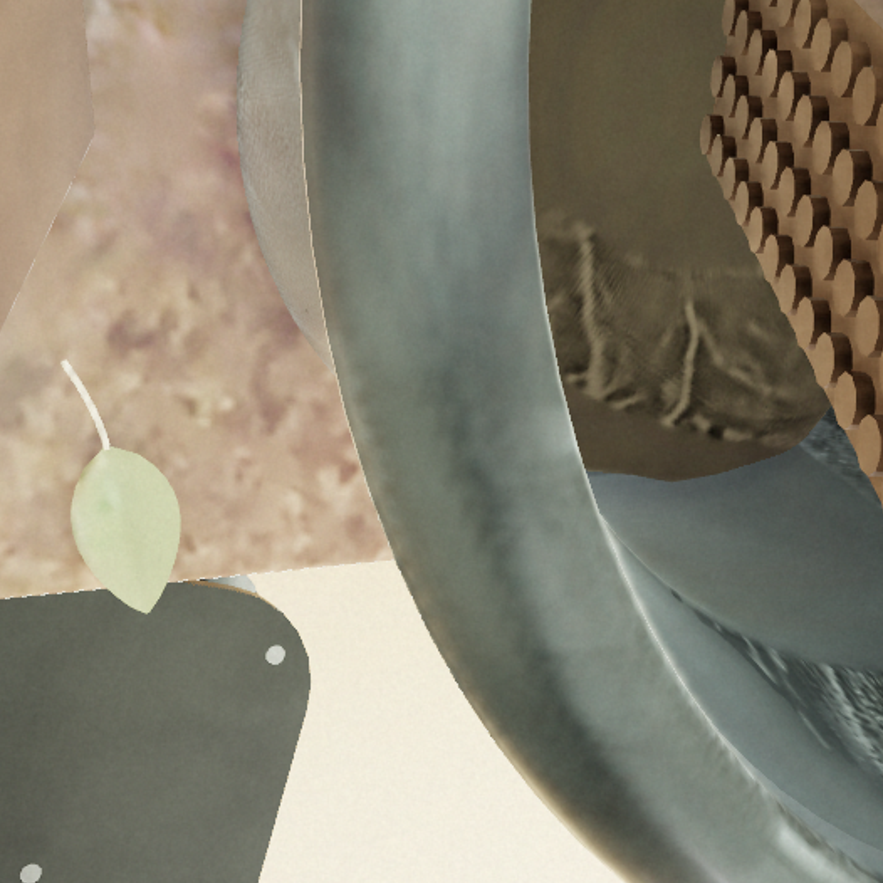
Prompt: In this image, how far are the gripper's fingertips from the green leaf?
Response: 14.1 centimeters

Prompt: how much further forward from the fingertips to point (667, 229)
Response: 10.1 centimeters

Prompt: How far into the scene is point (709, 297), counting from the camera?
Response: 22.8 centimeters

Prompt: Figure out whether point (667, 229) lies left or right of the hand.
Response: right

Prompt: I'm aiming for point (709, 297): left or right from here?
Response: right

